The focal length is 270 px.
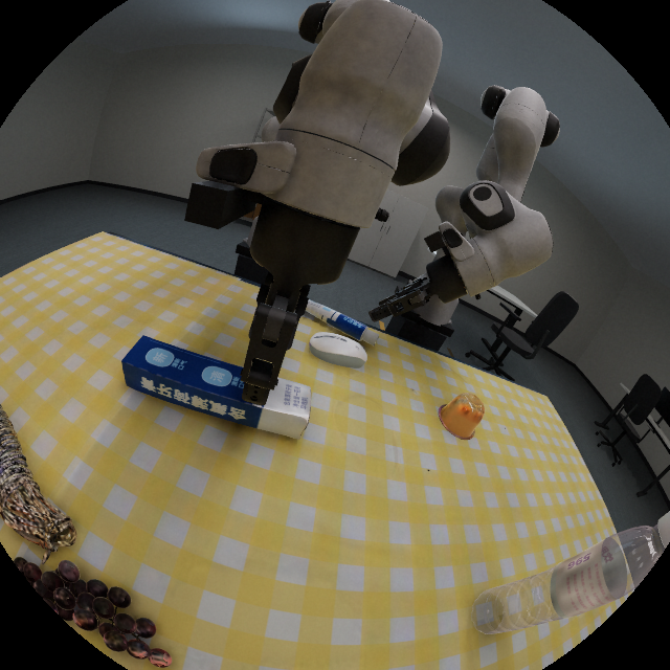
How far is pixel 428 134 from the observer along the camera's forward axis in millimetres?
194

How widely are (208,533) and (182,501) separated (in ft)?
0.123

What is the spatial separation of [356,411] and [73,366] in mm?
392

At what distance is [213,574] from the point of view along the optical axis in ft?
0.468

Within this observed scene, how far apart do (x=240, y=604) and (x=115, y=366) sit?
297 mm

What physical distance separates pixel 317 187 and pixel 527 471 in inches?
21.53

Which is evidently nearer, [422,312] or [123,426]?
[123,426]

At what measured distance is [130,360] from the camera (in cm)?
23.7

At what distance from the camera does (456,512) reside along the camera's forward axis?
27.0 cm

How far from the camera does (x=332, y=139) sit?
127 mm

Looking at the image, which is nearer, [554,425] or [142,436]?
[142,436]

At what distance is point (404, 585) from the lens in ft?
0.584

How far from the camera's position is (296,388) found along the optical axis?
30.5 cm

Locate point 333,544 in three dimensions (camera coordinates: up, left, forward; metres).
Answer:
(-0.198, 0.001, 0.203)

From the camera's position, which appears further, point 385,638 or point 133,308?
point 133,308

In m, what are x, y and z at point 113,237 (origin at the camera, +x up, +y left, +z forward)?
(0.260, 0.587, 0.518)

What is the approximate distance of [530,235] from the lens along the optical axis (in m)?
0.311
